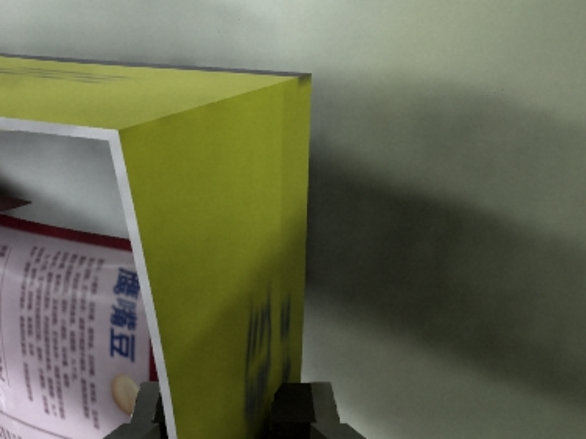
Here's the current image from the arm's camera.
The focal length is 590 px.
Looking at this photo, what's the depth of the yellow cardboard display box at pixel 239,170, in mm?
About 99mm
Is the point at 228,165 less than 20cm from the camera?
Yes
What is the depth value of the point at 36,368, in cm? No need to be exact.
About 16cm
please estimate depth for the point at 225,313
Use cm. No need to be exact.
About 10cm
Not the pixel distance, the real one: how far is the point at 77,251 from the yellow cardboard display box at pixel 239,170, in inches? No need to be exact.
About 3in
